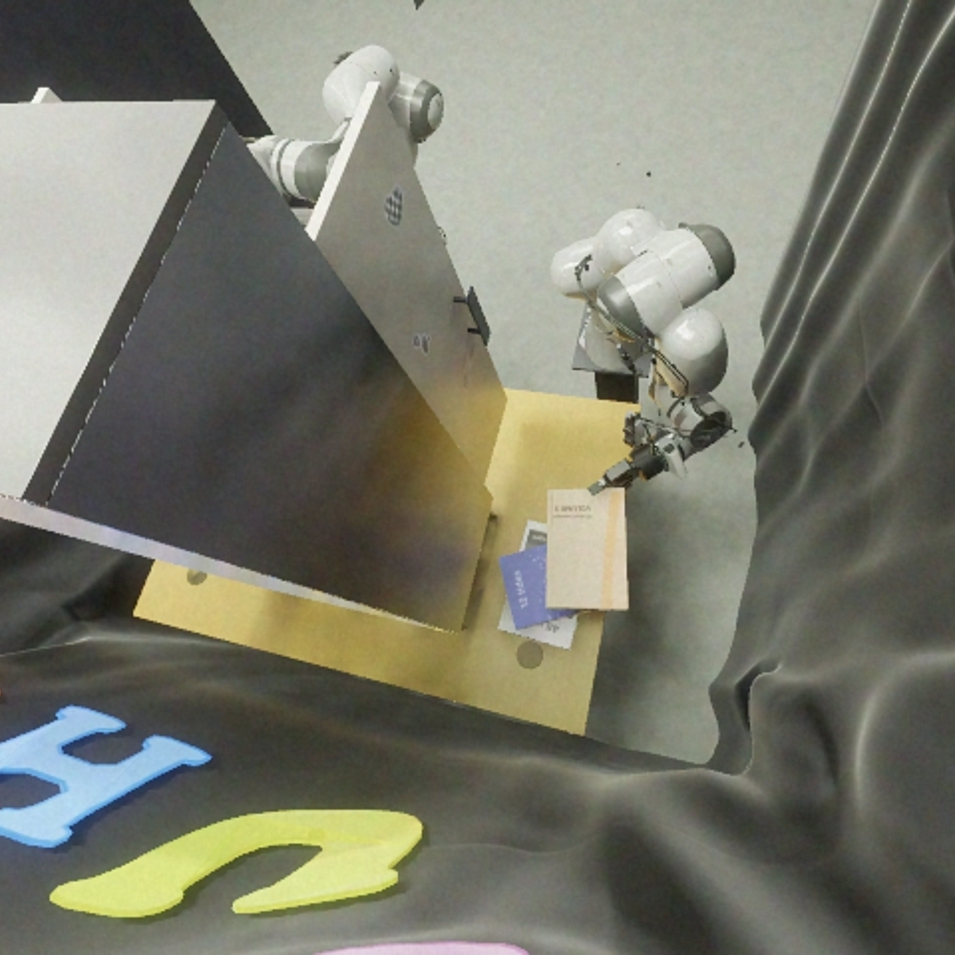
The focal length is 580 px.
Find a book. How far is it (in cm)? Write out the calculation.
Pixel: (534, 599)
Edge pixels: (532, 549), (551, 620)
Size in pixels = sqrt((551 - 532)**2 + (620 - 549)**2) = 73 px
Physical size ~ 16.3 cm
Depth = focal length * physical size / size in pixels = 580 * 16.3 / 73 = 129.5 cm
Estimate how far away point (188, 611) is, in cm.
152.3
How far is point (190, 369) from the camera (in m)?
0.446
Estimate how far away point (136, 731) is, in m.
1.104
